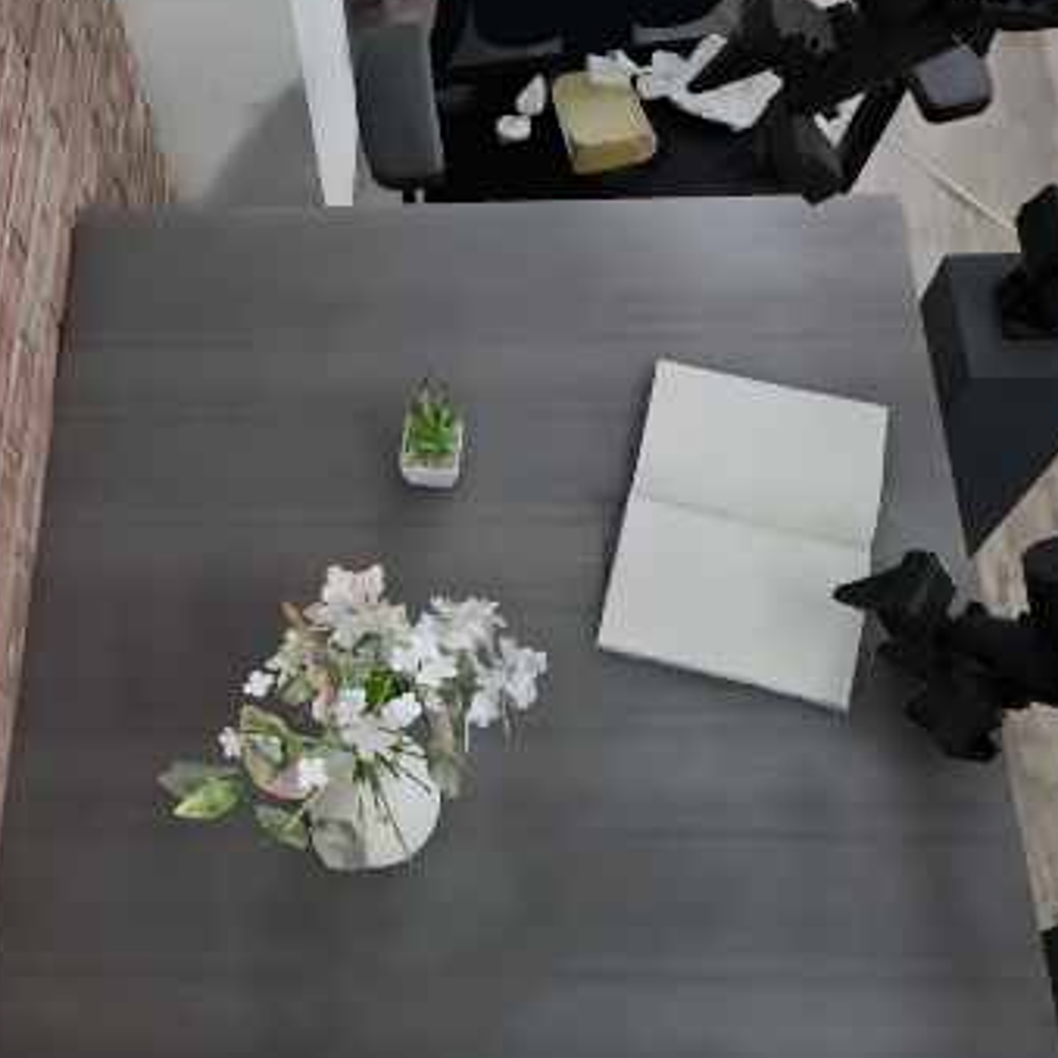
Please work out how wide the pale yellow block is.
about 11 cm

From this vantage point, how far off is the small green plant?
about 124 cm

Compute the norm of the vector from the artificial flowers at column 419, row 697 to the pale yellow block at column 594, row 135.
about 108 cm

